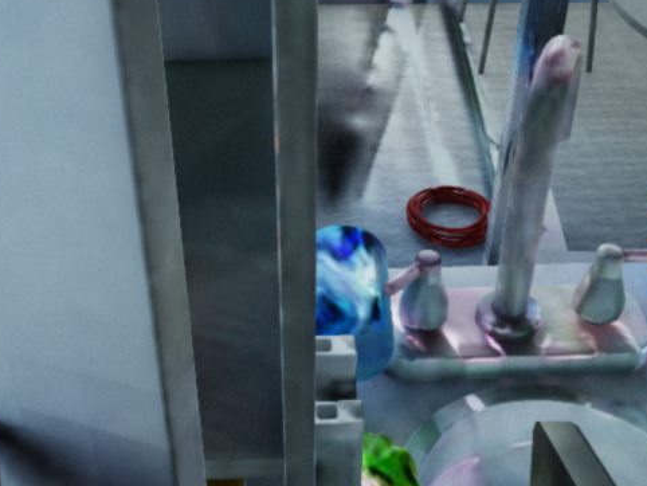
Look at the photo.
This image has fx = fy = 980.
- the point at (638, 474) vs the point at (157, 67) closest: the point at (157, 67)
- lens-to-point at (485, 300) distance: 563 millimetres
- farther of the point at (638, 449) and the point at (125, 293): the point at (638, 449)
- range the point at (125, 293) to the point at (365, 265): 411 millimetres
- camera depth of the point at (365, 265): 532 millimetres
- the point at (180, 42) camera depth: 505 millimetres
- the point at (485, 300) to the point at (180, 42) dist: 222 millimetres
